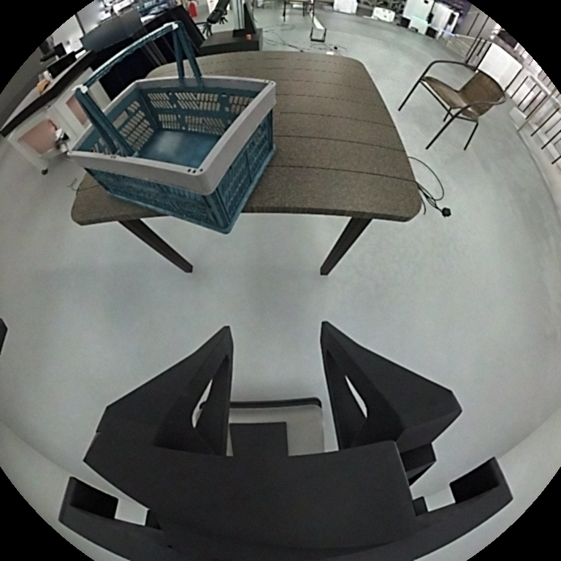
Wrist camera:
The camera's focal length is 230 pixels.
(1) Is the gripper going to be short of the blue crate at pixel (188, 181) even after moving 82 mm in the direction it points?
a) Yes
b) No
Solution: a
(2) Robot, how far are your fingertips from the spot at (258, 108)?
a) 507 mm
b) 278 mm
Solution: b
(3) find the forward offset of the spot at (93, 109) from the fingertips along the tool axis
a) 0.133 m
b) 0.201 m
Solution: a
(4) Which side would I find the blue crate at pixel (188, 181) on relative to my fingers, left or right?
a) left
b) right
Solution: a
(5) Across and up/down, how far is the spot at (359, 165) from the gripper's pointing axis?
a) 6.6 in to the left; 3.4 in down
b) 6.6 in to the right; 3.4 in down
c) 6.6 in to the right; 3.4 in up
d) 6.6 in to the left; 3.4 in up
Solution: c
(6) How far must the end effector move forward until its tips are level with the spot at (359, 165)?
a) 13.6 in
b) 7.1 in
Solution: a
